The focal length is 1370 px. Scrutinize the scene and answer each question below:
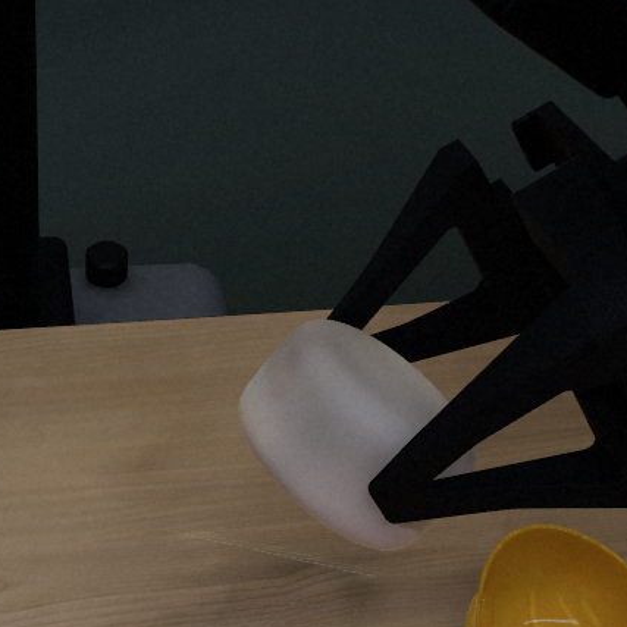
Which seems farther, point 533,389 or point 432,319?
point 432,319

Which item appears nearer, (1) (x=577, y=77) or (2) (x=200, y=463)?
(1) (x=577, y=77)

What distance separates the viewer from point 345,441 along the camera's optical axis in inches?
14.21

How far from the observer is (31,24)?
3.063ft

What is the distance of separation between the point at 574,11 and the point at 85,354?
35.2 cm

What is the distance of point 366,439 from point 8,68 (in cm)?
65.1

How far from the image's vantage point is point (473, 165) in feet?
1.310

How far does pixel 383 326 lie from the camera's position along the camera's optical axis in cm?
65.3

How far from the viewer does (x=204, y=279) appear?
132.3 cm

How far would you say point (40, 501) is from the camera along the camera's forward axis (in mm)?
554

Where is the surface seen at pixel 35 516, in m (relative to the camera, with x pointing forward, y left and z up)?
(0.549, 0.111, -0.081)

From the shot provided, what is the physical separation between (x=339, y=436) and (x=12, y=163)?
0.687m

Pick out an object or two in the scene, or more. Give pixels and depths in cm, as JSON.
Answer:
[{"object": "white rounded disc", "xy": [320, 444], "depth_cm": 36.3}]

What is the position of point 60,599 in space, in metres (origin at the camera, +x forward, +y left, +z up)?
(0.522, 0.096, -0.109)

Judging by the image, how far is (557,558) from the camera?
20.14 inches

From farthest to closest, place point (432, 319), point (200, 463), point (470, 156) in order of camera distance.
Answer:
point (200, 463) > point (432, 319) > point (470, 156)

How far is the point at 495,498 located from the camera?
0.364 meters

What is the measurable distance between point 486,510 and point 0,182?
28.69 inches
